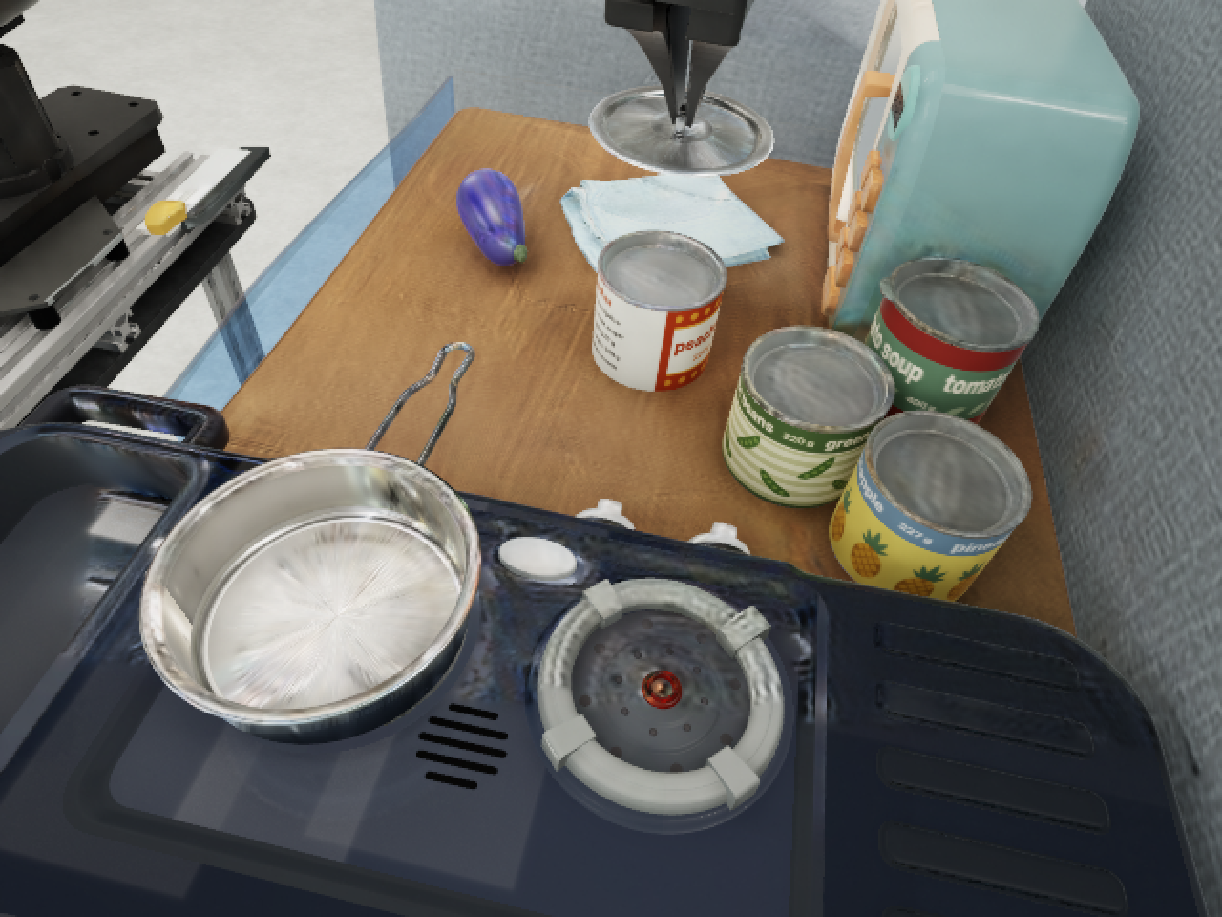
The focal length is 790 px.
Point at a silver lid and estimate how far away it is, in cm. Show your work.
Position in the image: (667, 148)
Edges: (590, 123), (772, 141)
Apparent size = √((772 - 590)² + (141 - 123)²) = 183 px
True size ≈ 9.8 cm
Depth = focal length · true size / apparent size = 790 · 9.8 / 183 = 42.3 cm
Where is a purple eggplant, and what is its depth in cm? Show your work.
Position in the image: (482, 201)
Edges: (480, 170), (504, 265)
Apparent size = √((504 - 480)² + (265 - 170)²) = 98 px
True size ≈ 6.2 cm
Depth = focal length · true size / apparent size = 790 · 6.2 / 98 = 50.0 cm
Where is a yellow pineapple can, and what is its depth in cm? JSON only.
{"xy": [938, 558], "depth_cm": 31.5}
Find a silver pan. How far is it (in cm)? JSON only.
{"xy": [317, 564], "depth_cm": 27.6}
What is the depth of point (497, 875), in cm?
22.7
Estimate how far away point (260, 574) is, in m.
0.272
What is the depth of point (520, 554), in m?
0.294
